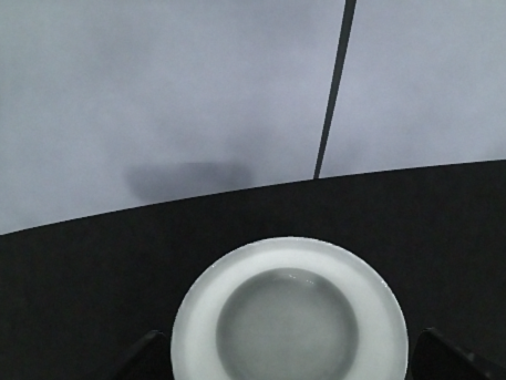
<question>Figure out if the end effector must move up or down in its own image frame to point at the point at x=199, y=208.</question>
<answer>up</answer>
<question>To have my jaws aim straight at the point at x=236, y=17, which way in my camera view: up or down?</question>
<answer>up</answer>
<question>Estimate the straight-line distance from the gripper tips to the point at x=176, y=296.</question>
<answer>109 mm</answer>
<question>So is the point at x=199, y=208 left of the fingers, or right of them?</question>
<answer>left</answer>
<question>In the left-right direction, how far is the point at x=236, y=17 from the fingers?</question>
<answer>20 mm left</answer>
